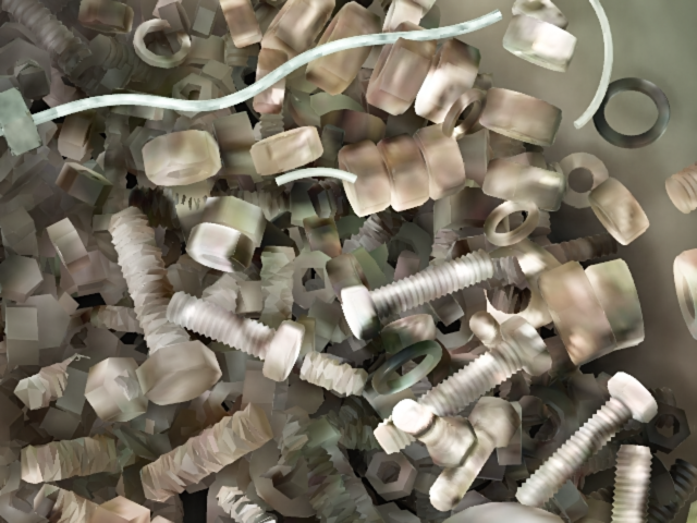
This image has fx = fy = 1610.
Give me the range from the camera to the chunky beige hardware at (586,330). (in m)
~0.357m.
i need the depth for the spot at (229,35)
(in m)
~0.393m.
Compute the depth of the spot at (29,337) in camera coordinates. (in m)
~0.348m.
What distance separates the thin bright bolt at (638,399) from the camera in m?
~0.355m.
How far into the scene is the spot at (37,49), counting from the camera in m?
~0.375m.
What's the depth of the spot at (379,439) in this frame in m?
~0.343m.
